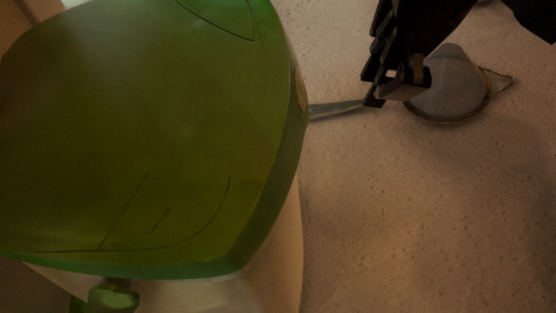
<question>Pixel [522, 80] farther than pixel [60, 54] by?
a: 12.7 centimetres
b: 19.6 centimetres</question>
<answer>b</answer>
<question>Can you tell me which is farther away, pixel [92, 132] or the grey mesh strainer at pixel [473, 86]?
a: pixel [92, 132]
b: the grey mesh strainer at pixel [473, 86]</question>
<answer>b</answer>
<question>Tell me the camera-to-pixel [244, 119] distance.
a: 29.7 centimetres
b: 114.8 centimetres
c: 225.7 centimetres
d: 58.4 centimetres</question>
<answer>a</answer>
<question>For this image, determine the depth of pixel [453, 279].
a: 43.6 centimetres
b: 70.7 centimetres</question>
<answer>a</answer>
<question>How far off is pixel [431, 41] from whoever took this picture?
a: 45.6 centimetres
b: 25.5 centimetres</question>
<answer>a</answer>
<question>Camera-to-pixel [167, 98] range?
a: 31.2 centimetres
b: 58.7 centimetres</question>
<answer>a</answer>
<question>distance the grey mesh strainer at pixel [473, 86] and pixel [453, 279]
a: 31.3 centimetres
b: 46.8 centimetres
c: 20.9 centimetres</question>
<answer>c</answer>
